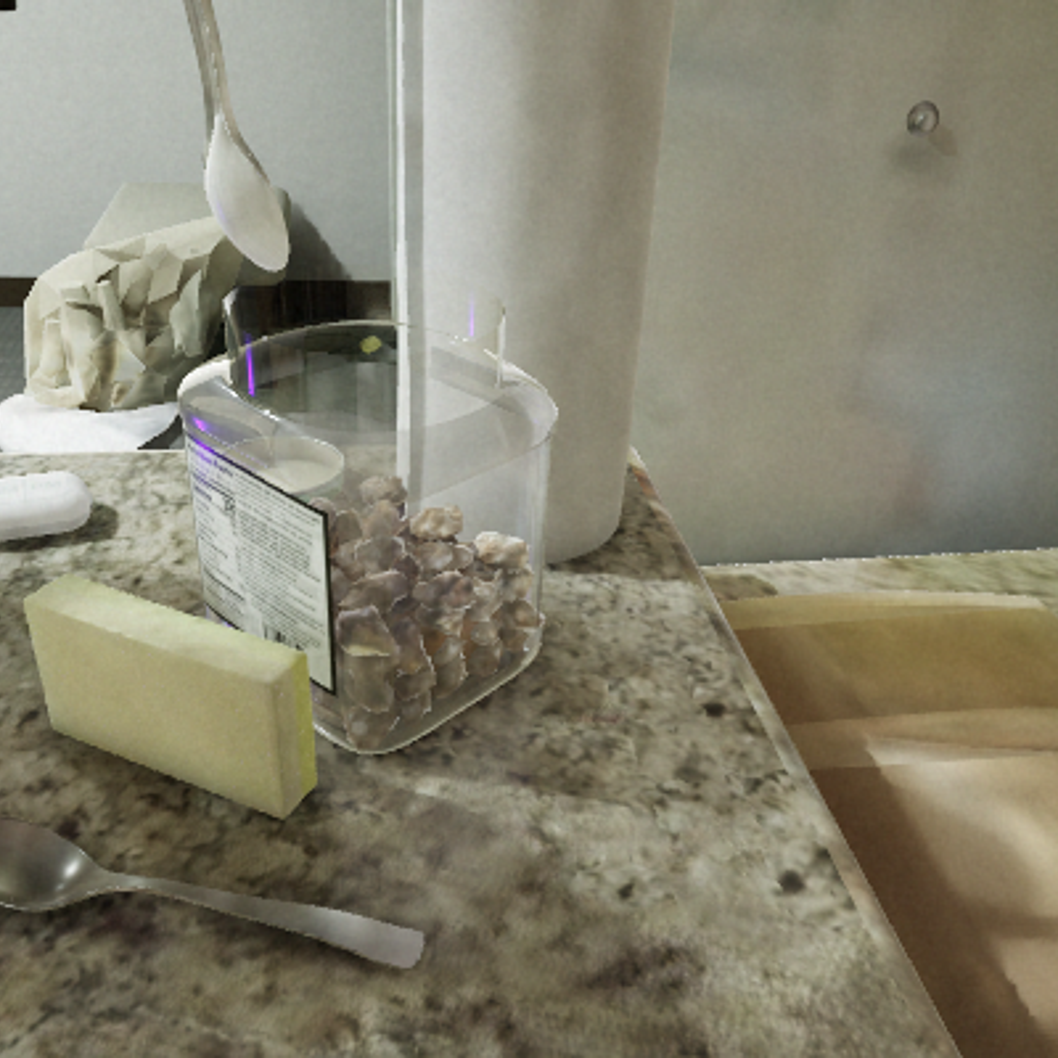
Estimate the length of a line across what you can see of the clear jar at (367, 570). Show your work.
Physical span ≈ 20.9 cm
Edge pixels: (367, 264), (367, 753)
Span in pixels = 753 - 264 = 489 px
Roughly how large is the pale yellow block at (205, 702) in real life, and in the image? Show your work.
Physical span ≈ 11.9 cm
Edge pixels: (31, 637), (314, 743)
Span in pixels = √((314 - 31)² + (743 - 637)²) = 302 px
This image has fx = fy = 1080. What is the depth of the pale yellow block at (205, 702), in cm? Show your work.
Depth = focal length × physical span / span in pixels = 1080 × 11.9 / 302 = 42.6 cm
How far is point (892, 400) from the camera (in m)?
2.154
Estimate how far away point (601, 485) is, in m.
0.586
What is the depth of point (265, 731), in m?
0.394
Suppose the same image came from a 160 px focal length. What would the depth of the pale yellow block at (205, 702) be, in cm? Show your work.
Depth = focal length × physical span / span in pixels = 160 × 11.9 / 302 = 6.3 cm
